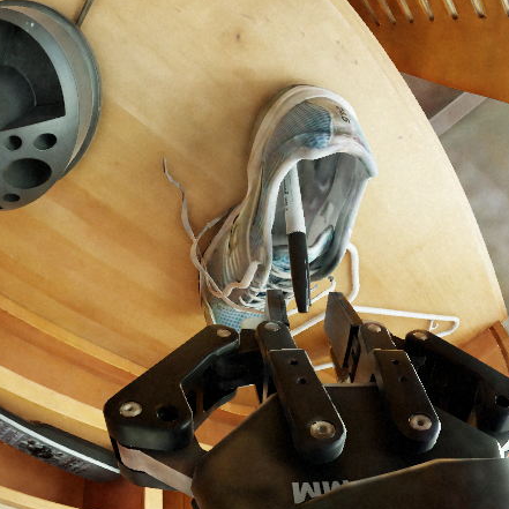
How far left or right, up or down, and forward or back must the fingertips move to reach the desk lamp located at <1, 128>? Left: 182 millimetres, then up: 106 millimetres, then forward: 39 millimetres
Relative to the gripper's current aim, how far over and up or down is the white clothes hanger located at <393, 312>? Right: 172 millimetres, then down: 121 millimetres
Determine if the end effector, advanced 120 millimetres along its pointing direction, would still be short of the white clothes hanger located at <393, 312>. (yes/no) Yes
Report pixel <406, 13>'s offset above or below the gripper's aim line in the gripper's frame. Up: 277 millimetres
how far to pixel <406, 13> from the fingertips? About 416 millimetres
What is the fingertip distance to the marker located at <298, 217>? About 71 millimetres
